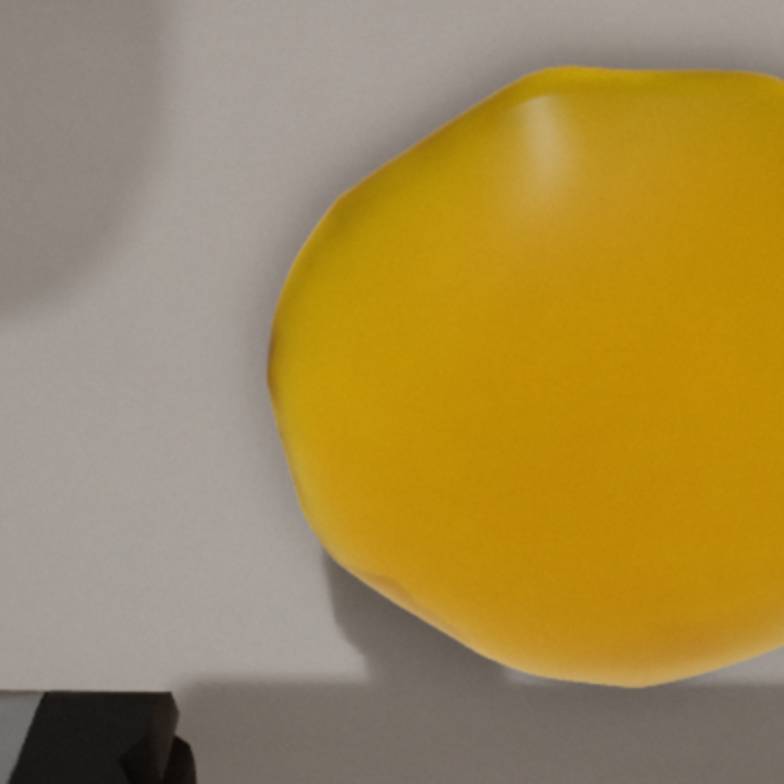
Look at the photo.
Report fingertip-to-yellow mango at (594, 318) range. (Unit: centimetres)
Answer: Estimated at 3.6 cm.
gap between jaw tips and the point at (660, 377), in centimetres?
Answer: Approximately 3.1 cm.
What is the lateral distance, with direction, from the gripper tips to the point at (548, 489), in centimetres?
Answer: 0.6 cm to the left, approximately.
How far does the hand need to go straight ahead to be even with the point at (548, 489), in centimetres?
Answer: It's 2.3 cm.
